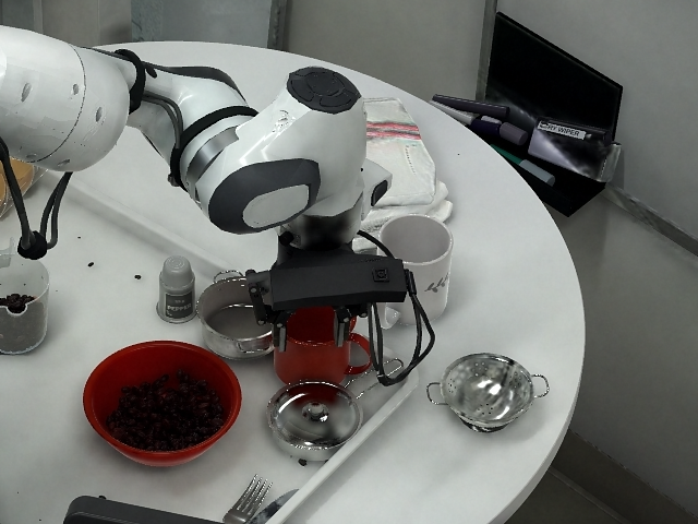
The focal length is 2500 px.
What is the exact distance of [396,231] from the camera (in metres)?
2.757

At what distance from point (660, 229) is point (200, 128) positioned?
97.6 cm

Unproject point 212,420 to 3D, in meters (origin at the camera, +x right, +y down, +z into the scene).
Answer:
(-0.143, 0.165, 2.607)

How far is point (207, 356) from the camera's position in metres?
2.630

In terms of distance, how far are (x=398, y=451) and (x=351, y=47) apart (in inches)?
37.43

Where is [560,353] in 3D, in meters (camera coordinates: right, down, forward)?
(0.231, 0.100, 2.740)

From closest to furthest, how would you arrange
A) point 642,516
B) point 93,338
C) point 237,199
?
point 237,199
point 93,338
point 642,516

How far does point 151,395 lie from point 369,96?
576 millimetres

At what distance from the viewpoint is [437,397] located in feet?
8.805

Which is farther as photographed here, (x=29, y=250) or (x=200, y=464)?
(x=200, y=464)

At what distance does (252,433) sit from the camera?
2628 mm

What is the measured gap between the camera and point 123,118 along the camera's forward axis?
2.173m

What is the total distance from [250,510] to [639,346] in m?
0.914

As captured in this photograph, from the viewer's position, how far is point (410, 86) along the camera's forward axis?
3388mm

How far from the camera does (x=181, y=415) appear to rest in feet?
8.634

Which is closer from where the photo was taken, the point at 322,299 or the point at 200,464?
the point at 322,299

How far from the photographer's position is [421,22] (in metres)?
3.304

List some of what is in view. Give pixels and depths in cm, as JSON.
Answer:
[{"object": "small steel pan", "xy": [316, 454], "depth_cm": 259.1}, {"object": "grey container", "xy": [176, 295], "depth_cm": 271.2}, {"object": "fork", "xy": [236, 517], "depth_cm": 254.0}, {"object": "steel colander", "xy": [480, 385], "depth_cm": 268.2}]
